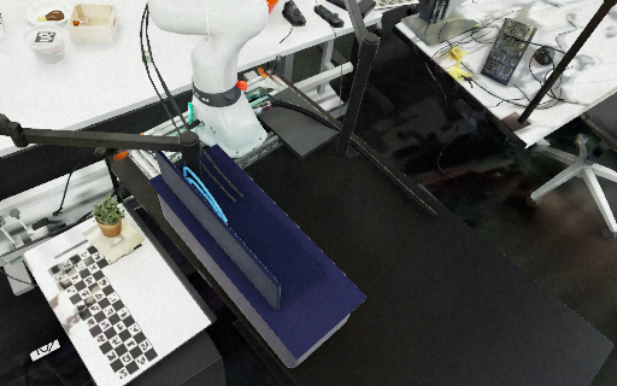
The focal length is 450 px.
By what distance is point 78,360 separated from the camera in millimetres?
1657

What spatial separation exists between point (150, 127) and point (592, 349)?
209.5 centimetres

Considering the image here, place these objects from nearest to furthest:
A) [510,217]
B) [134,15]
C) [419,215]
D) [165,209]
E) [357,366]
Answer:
[357,366] < [165,209] < [419,215] < [134,15] < [510,217]

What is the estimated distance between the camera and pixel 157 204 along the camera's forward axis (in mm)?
1139

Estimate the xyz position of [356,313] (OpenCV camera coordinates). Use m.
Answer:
(0.109, 0.274, 1.027)

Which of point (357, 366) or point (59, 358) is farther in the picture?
point (59, 358)

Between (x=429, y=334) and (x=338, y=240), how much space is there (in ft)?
1.00

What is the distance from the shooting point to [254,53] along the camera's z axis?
1.58 m

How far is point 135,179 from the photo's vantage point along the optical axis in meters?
1.18

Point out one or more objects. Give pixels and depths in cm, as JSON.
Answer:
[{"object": "dark blue box", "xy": [313, 306], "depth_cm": 86.8}, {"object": "chequered board", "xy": [119, 333], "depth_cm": 97.8}, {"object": "black elongated block", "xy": [293, 18], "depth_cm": 169.0}]

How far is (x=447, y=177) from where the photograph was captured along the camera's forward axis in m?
2.37

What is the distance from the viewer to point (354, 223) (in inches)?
45.92

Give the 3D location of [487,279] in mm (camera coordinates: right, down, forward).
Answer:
(443, 213, 1112)

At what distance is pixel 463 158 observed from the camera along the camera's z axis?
2461 millimetres

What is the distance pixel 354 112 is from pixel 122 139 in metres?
0.56

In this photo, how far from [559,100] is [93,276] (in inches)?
62.60

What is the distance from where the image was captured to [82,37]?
58.83 inches

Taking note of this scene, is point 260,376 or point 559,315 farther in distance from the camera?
point 260,376
